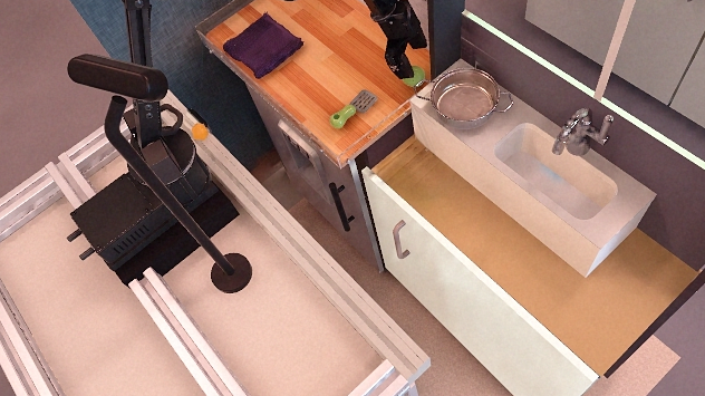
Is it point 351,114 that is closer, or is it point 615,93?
point 351,114

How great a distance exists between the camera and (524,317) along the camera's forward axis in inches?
31.39

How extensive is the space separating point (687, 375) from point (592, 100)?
0.705m

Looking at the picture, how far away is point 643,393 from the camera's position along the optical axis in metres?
1.129

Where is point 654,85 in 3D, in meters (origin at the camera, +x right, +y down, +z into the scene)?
(0.708, -0.265, 1.376)

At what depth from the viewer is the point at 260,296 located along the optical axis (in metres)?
0.841

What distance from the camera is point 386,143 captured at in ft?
3.054

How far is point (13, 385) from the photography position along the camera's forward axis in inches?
30.97

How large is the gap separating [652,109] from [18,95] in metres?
1.793

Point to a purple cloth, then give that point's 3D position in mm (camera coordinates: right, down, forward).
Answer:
(264, 48), at (-149, -254, 995)

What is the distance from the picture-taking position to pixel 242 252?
34.65 inches

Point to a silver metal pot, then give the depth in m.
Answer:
[464, 96], 0.871 m

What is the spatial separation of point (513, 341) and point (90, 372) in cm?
62.1

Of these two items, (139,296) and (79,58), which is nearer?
(79,58)

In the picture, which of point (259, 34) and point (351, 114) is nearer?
point (351, 114)

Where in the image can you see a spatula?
(338, 116)

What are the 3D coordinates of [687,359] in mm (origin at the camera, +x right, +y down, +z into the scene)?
(656, 317, 1147)

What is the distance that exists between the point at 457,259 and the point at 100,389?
0.532 meters

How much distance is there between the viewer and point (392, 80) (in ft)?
3.067

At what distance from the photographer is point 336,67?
0.966 meters
